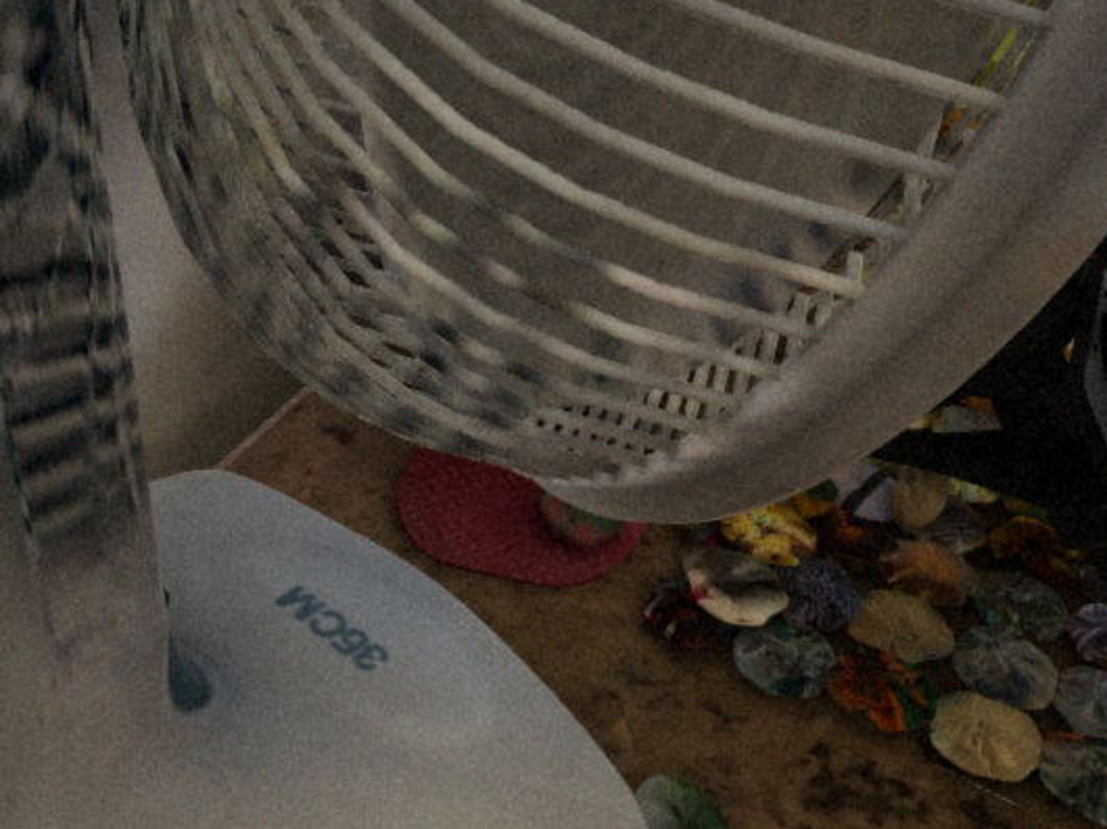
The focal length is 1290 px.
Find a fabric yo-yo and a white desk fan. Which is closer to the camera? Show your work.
Fabric yo-yo: at (907, 495), depth: about 51.1 cm
White desk fan: at (621, 122), depth: about 25.1 cm
Compare the depths: 25.1 < 51.1
Closer: white desk fan
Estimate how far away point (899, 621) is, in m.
0.481
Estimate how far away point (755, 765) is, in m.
0.429
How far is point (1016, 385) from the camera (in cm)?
45.2
